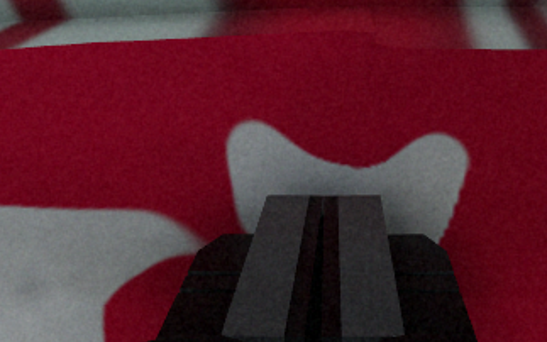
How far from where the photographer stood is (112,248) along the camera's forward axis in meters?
0.107

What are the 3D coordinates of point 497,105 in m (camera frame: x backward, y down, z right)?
(-0.095, -0.008, 0.026)

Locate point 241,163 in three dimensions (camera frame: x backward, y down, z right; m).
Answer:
(-0.102, -0.001, -0.004)

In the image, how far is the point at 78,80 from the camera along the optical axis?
3.84 inches

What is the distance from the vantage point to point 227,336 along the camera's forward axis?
0.218 feet

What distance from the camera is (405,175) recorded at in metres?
0.101

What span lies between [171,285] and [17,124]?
0.097 ft

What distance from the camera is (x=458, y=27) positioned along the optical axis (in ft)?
0.337

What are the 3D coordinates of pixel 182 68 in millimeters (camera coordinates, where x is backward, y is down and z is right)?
(-97, -12, -10)

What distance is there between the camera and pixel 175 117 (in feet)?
0.322

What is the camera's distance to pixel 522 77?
9.3 cm

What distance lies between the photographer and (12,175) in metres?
0.101

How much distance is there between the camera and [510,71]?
93mm

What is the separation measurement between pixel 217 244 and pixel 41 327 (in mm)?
36
